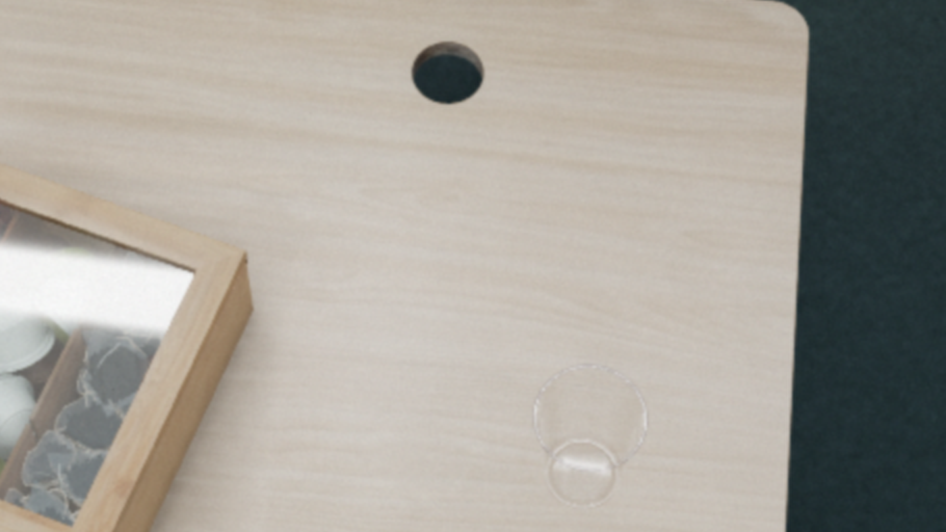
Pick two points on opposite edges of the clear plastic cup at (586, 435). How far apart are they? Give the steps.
Physical size ≈ 6.5 cm
Edges: (534, 407), (629, 458)
Size in pixels = √((629 - 534)² + (458 - 407)²) = 108 px
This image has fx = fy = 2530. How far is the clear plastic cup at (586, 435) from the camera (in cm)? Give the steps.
Depth = focal length · physical size / size in pixels = 2530 · 6.5 / 108 = 152.3 cm
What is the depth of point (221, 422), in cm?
162.3
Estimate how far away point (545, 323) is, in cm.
165.6
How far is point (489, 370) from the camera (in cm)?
163.9
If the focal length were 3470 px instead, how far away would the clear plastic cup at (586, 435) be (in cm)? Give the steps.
Depth = focal length · physical size / size in pixels = 3470 · 6.5 / 108 = 208.8 cm
